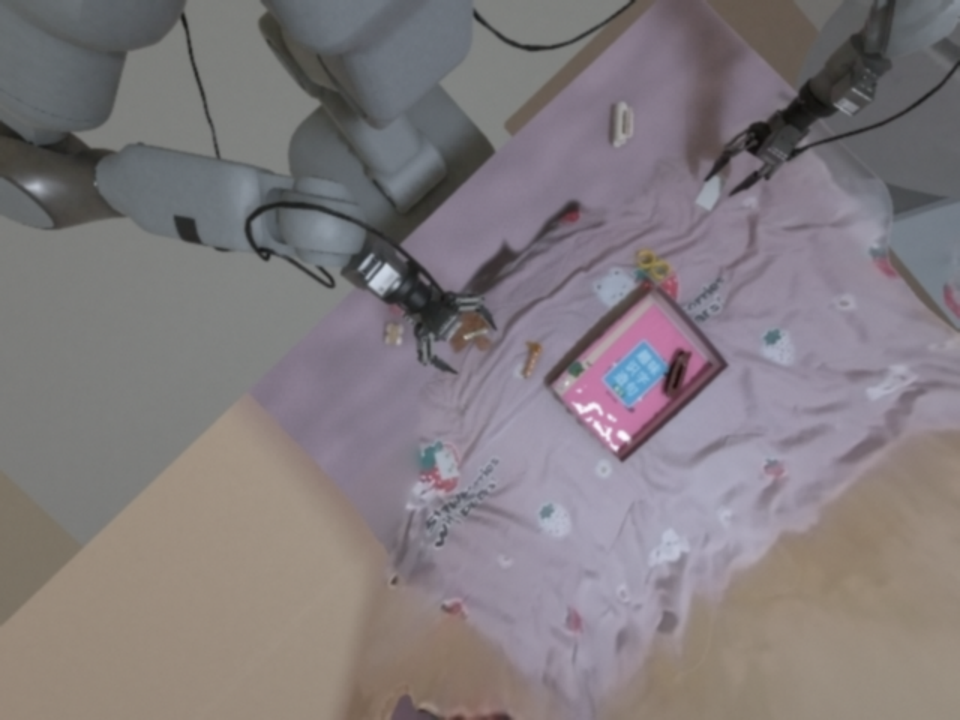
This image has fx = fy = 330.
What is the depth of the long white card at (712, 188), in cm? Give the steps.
True span ≈ 9.0 cm
Edge pixels: (700, 209), (721, 174)
Span in pixels = sqrt((721 - 700)^2 + (209 - 174)^2) = 41 px
Distance from the camera = focal length * true span / span in pixels = 330 * 9.0 / 41 = 72.4 cm
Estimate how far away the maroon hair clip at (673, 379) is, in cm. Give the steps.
True span ≈ 10.6 cm
Edge pixels: (668, 397), (683, 351)
Span in pixels = sqrt((683 - 668)^2 + (397 - 351)^2) = 48 px
Distance from the camera = focal length * true span / span in pixels = 330 * 10.6 / 48 = 72.9 cm
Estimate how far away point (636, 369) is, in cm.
74.4
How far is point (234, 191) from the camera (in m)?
0.361
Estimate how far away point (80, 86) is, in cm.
29.6
